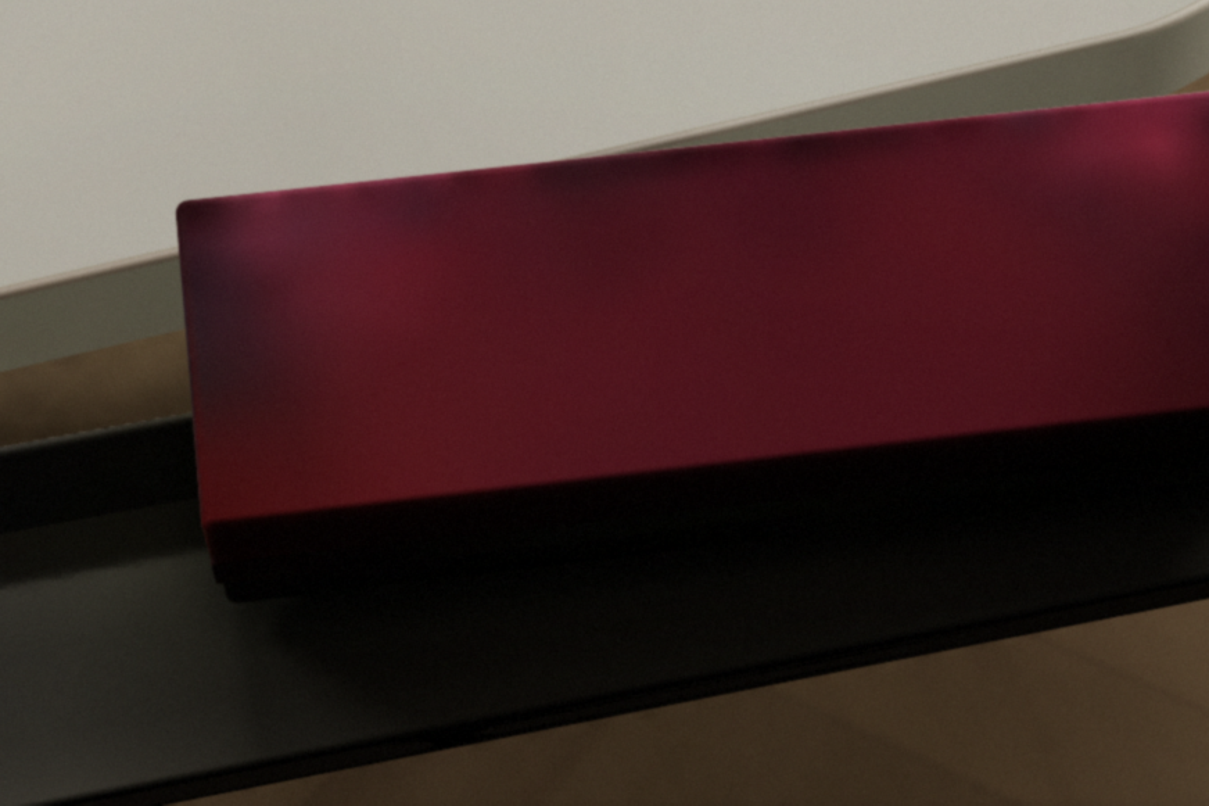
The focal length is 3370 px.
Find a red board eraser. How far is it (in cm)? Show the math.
Location: (1023, 257)
Edges: (712, 144), (754, 540)
Apparent size = √((754 - 712)² + (540 - 144)²) = 398 px
Actual size ≈ 5.1 cm
Depth = focal length × actual size / apparent size = 3370 × 5.1 / 398 = 43.2 cm
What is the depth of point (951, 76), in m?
0.766
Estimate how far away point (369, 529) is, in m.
0.405
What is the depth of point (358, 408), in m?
0.404
